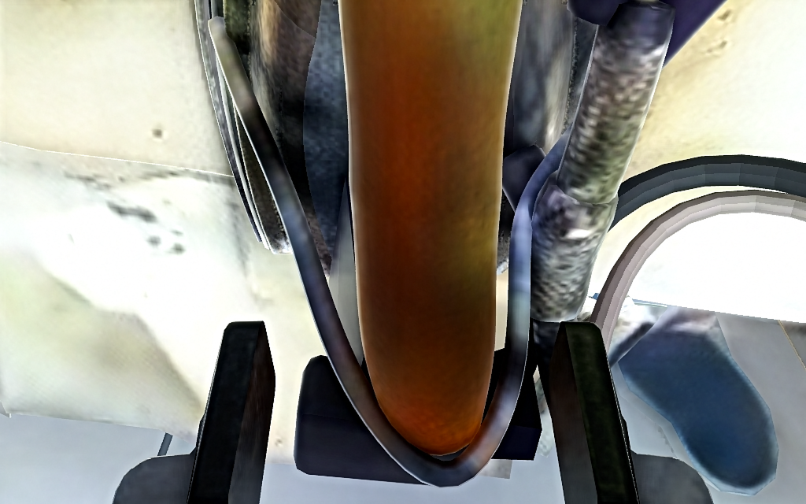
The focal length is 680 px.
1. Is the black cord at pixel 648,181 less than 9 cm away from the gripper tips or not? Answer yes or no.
no
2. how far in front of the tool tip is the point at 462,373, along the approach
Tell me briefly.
0.5 cm in the pointing direction.
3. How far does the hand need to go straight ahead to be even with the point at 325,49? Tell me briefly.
Something like 8.5 cm.
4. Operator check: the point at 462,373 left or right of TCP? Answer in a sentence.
It's right for the point at 462,373.
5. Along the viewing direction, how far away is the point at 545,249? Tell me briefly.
Approximately 19.2 cm.
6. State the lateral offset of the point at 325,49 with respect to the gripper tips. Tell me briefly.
About 2.3 cm to the left, I think.
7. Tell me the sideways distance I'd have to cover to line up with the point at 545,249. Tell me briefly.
Roughly 3.9 cm to the right for the point at 545,249.
